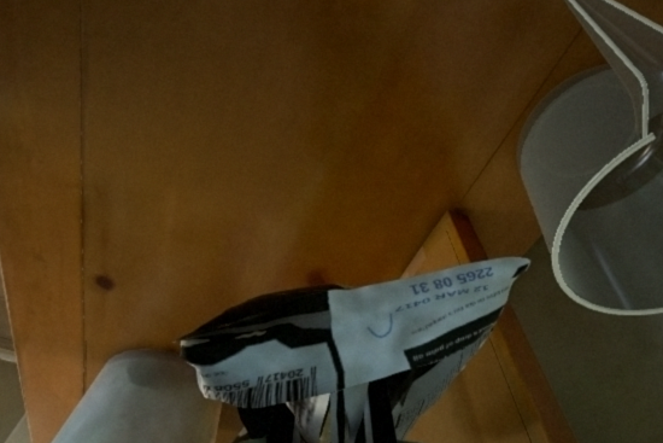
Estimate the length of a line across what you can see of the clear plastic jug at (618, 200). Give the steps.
Actual size ≈ 17.4 cm
Opposite edges: (618, 3), (618, 315)
Apparent size = 315 - 3 = 312 px
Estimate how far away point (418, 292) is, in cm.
12.5
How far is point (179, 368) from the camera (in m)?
0.485
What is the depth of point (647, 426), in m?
0.260
